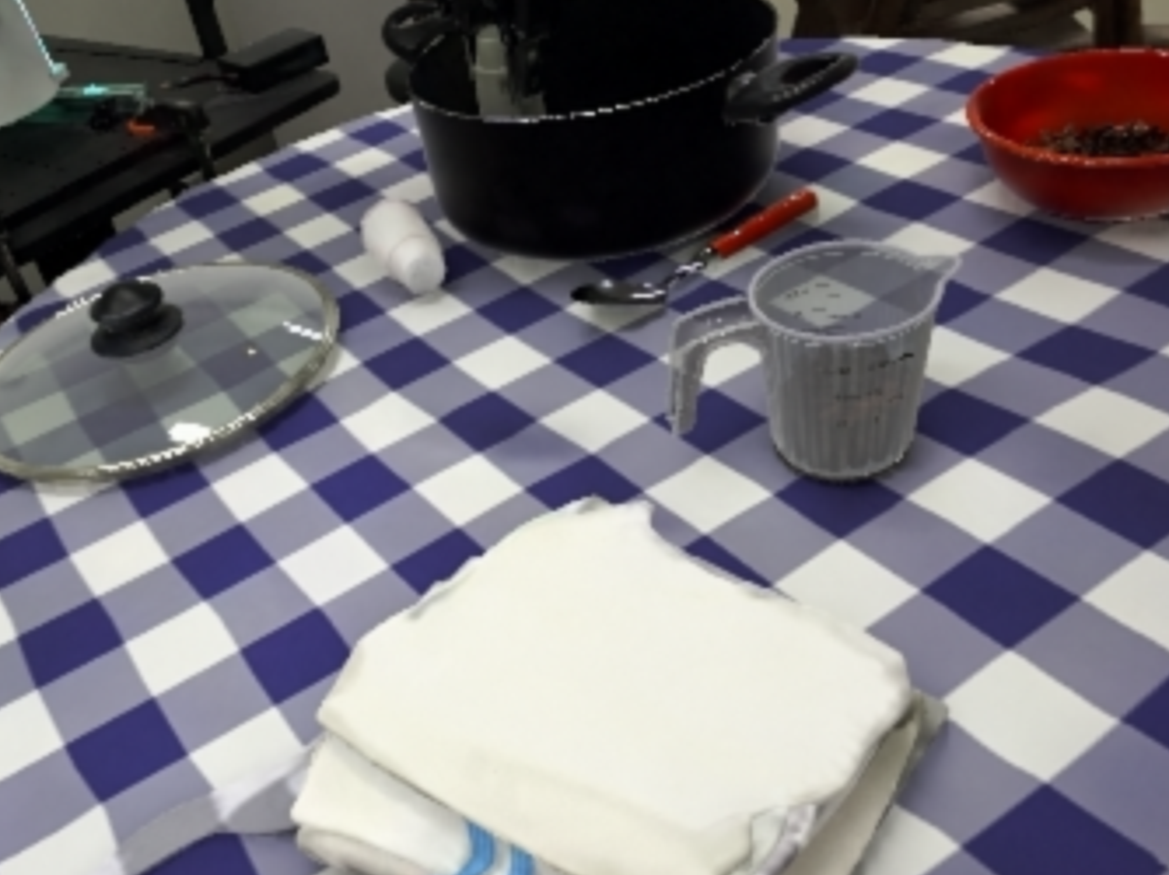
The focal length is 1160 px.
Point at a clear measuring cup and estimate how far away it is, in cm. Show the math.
Location: (845, 425)
Edges: (686, 311), (923, 378)
Span in pixels = √((923 − 686)² + (378 − 311)²) = 246 px
Physical span ≈ 10.8 cm
Distance from the camera = focal length × physical span ÷ span in pixels = 1160 × 10.8 ÷ 246 = 50.9 cm
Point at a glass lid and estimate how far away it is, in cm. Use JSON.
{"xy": [78, 400], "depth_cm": 68.3}
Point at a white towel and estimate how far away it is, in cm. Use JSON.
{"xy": [673, 666], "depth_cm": 41.7}
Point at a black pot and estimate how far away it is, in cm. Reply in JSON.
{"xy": [666, 145], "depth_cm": 68.6}
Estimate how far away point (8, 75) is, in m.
1.014
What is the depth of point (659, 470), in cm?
57.4
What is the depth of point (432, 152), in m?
0.756
